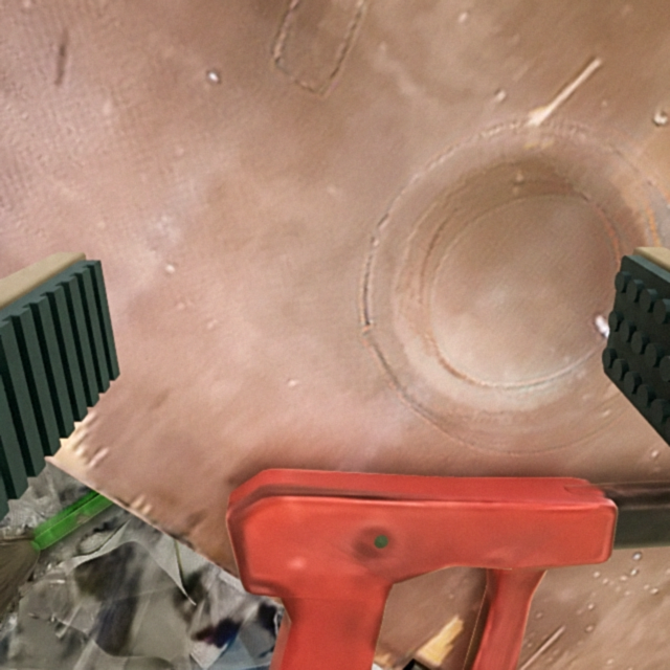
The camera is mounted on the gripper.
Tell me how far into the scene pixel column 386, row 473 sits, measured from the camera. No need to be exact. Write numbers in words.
eight inches

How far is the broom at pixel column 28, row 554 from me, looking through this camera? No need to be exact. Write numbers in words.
thirty-nine inches

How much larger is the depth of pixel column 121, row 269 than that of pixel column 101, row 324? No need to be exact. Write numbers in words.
three inches

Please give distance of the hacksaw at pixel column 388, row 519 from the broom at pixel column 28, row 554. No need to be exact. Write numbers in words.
forty inches

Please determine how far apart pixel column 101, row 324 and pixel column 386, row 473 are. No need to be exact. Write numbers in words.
five inches

